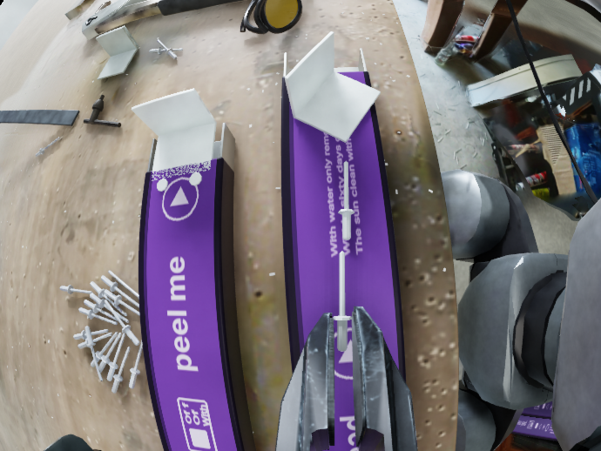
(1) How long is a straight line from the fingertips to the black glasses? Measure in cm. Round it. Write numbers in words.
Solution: twenty-two centimetres
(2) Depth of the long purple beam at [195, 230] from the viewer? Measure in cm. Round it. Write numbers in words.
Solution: fourteen centimetres
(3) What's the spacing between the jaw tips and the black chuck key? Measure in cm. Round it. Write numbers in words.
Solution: twenty-seven centimetres
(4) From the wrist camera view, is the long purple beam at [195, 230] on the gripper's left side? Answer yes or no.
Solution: yes
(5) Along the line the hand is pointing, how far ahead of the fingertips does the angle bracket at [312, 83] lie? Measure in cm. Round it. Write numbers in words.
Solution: nine centimetres
